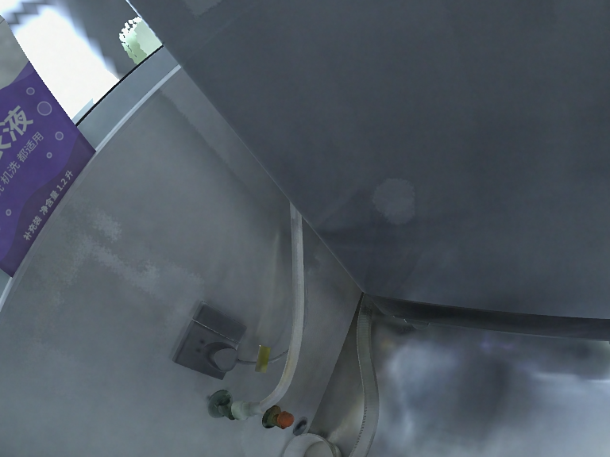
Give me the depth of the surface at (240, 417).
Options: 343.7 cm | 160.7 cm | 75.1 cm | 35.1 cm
35.1 cm
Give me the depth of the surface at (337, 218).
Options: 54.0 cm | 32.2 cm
32.2 cm
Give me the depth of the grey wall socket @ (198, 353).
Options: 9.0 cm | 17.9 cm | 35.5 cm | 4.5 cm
35.5 cm
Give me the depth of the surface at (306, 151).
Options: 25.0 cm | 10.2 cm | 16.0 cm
25.0 cm
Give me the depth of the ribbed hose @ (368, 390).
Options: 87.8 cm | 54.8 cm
54.8 cm
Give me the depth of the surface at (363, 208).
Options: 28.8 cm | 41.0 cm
28.8 cm
